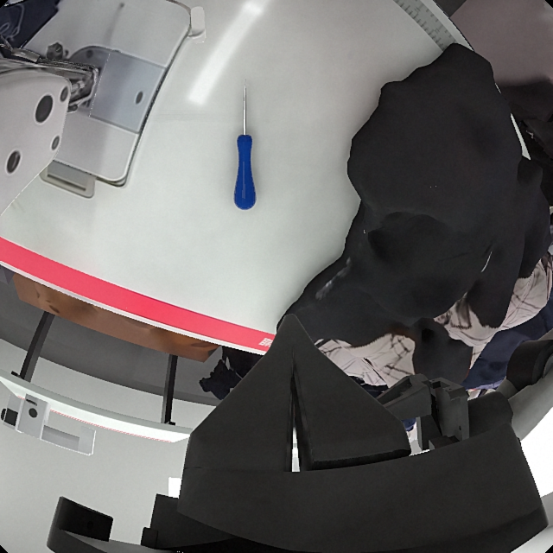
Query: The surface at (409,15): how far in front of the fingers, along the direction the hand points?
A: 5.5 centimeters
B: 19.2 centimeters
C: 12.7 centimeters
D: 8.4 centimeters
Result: C
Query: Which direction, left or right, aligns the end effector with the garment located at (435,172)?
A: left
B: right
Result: B
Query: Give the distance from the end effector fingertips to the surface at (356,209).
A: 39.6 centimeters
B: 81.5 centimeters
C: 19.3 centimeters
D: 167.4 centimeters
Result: C
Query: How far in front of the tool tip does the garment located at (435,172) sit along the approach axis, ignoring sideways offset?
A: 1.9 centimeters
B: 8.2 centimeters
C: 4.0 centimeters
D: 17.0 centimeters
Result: B
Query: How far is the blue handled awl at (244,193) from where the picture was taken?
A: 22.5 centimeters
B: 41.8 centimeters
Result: A
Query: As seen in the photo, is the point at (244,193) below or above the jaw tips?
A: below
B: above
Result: B
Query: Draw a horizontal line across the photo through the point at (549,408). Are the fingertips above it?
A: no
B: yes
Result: B
